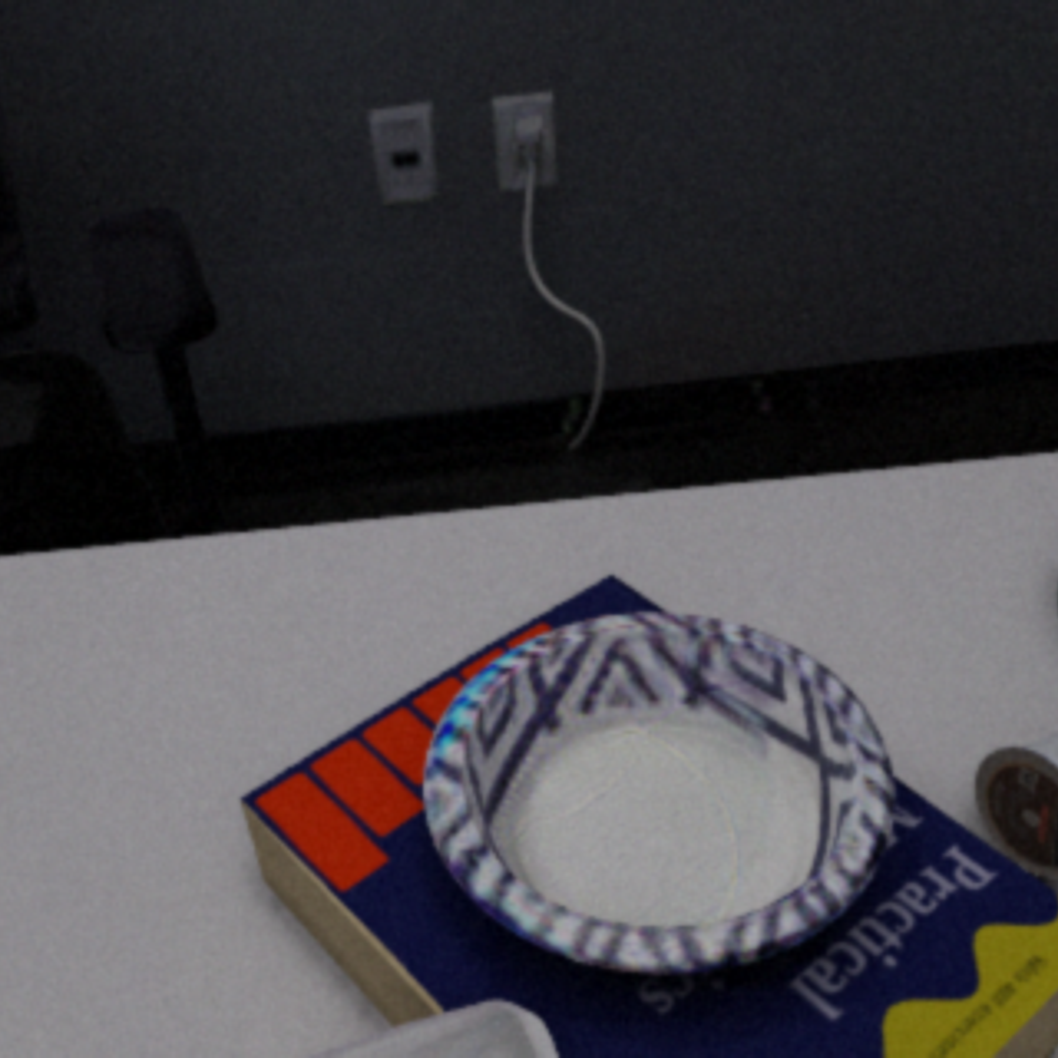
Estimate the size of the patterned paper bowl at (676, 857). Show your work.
True size ≈ 15.1 cm
Opposite edges: (424, 791), (895, 791)
Size in the image = 895 − 424 = 471 px
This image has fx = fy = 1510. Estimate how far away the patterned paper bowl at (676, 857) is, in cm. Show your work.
Distance from the camera = focal length × true size / size in the image = 1510 × 15.1 / 471 = 48.4 cm
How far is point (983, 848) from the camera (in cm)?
51.0
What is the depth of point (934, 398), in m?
2.05
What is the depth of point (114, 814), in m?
0.59
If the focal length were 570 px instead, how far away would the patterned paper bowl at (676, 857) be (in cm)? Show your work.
Distance from the camera = focal length × true size / size in the image = 570 × 15.1 / 471 = 18.3 cm
